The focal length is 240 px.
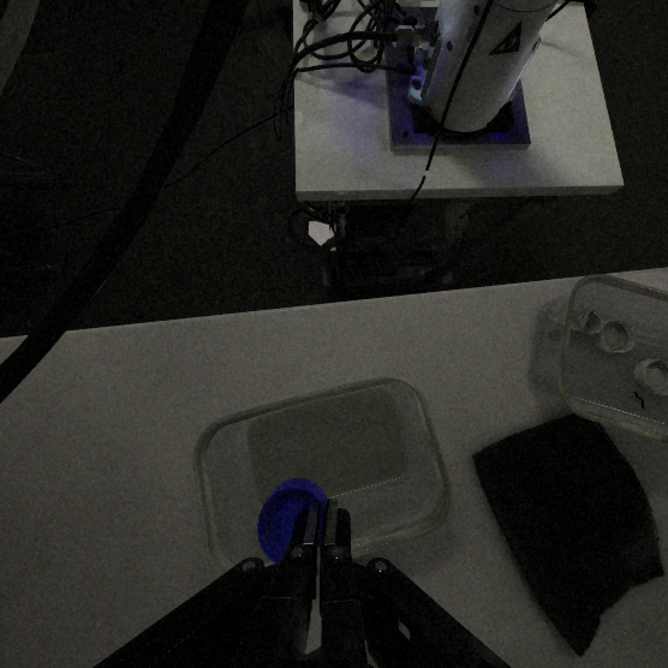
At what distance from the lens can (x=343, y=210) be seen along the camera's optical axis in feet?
1.548

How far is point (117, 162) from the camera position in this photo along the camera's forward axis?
4.095 feet

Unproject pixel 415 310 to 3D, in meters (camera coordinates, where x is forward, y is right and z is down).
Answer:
(0.236, 0.087, -0.028)

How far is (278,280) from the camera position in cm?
116.8

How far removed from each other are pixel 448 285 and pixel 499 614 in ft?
3.665

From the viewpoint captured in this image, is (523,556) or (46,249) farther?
(46,249)

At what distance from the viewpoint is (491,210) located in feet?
3.688

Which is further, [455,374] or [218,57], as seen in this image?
[455,374]

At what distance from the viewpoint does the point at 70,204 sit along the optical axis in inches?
49.16

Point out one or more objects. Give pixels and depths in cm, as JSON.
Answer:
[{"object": "round cap", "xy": [658, 373], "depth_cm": 21.5}]

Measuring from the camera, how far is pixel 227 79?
1242 millimetres

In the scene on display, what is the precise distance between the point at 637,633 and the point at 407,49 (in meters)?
0.808

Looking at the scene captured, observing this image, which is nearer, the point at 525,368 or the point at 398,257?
the point at 525,368

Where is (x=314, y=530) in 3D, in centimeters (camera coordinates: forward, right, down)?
(12.4, -0.7, 9.1)

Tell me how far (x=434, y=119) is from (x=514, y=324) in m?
0.388

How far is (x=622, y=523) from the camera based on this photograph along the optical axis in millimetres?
197

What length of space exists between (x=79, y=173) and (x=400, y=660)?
6.634 feet

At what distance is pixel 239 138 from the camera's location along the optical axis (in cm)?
121.9
